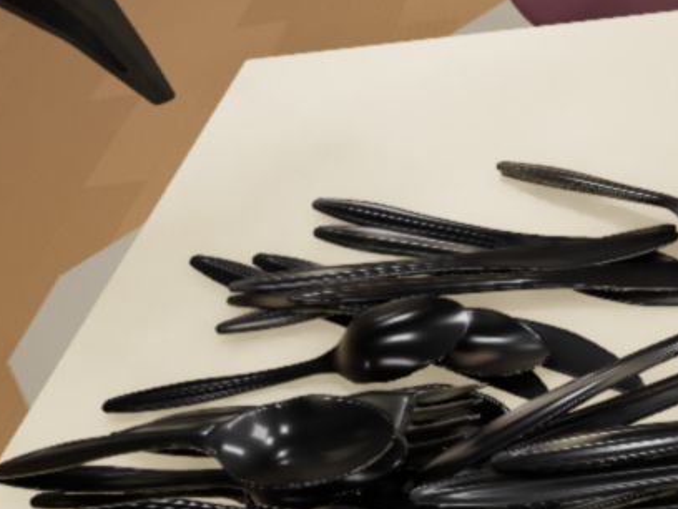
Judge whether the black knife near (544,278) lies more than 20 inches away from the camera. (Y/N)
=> N.
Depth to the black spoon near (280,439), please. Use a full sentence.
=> The black spoon near (280,439) lies at roughly 10.2 inches from the camera.
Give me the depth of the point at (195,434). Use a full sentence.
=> Measured from the camera, the point at (195,434) is 10.2 inches away.
